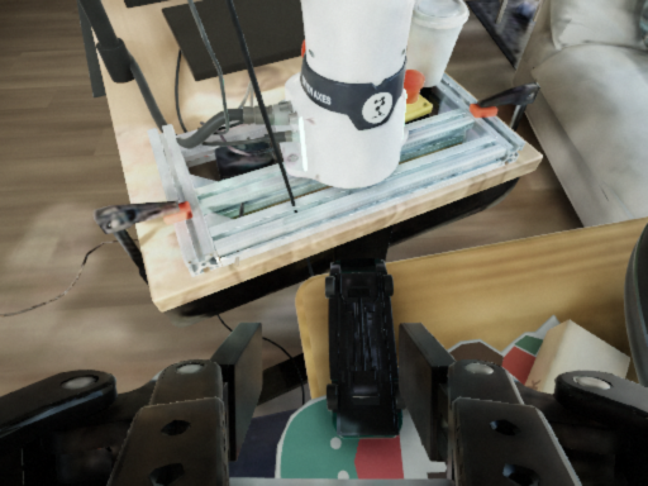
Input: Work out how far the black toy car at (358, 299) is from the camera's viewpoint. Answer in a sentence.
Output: The distance between the lens and the black toy car at (358, 299) is 15.2 centimeters.
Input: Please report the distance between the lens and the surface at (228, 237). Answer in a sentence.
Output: By my estimate, the surface at (228, 237) is 47.1 centimeters from the camera.
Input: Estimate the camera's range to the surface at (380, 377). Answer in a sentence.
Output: The surface at (380, 377) appears at a camera distance of 13.6 centimeters.
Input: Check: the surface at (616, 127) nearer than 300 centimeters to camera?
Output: Yes.
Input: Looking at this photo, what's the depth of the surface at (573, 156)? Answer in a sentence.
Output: The camera's distance to the surface at (573, 156) comes out to 136.4 centimeters.
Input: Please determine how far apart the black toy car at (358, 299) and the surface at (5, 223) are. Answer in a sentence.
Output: The straight-line distance between the black toy car at (358, 299) and the surface at (5, 223) is 173.7 centimeters.
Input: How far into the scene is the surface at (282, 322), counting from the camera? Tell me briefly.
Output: The camera depth at the surface at (282, 322) is 117.8 centimeters.
